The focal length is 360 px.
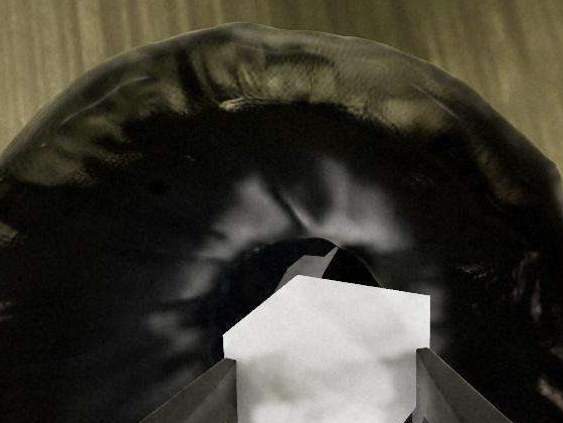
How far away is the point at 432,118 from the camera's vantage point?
0.404 ft

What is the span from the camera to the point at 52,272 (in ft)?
0.532

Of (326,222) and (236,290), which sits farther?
(236,290)

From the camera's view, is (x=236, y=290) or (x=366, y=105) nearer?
(x=366, y=105)

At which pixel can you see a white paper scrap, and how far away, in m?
(301, 369), 0.073 m

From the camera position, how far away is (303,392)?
2.80 inches

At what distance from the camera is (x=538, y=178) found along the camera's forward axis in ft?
0.372

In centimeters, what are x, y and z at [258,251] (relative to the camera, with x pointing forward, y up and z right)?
(32.3, -3.5, -1.6)

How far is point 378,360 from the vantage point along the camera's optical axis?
0.072 metres

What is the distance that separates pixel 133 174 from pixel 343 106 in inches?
3.52

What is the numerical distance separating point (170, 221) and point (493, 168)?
15.8 cm

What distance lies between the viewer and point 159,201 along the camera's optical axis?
181mm

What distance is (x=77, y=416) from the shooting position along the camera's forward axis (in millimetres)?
169

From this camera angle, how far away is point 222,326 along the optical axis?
1.065 ft

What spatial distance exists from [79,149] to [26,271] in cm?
5.1

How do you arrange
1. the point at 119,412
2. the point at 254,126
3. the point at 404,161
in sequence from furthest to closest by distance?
1. the point at 119,412
2. the point at 254,126
3. the point at 404,161

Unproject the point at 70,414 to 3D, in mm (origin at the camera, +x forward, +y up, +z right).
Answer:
(166, -87, -87)
